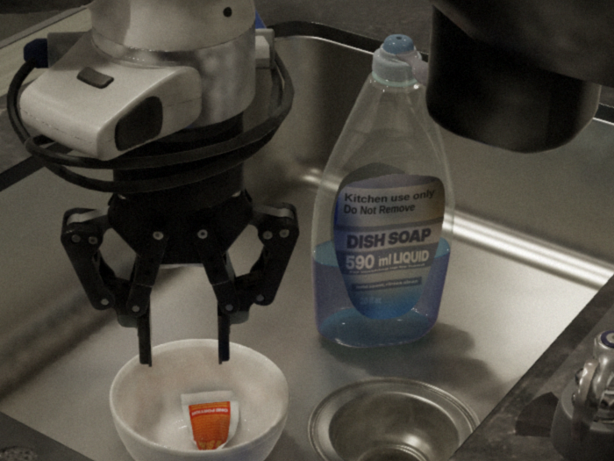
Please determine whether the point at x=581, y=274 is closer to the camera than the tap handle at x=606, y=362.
no

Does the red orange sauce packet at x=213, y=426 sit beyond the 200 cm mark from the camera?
no

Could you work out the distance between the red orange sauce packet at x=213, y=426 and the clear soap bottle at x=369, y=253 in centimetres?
16.7 cm

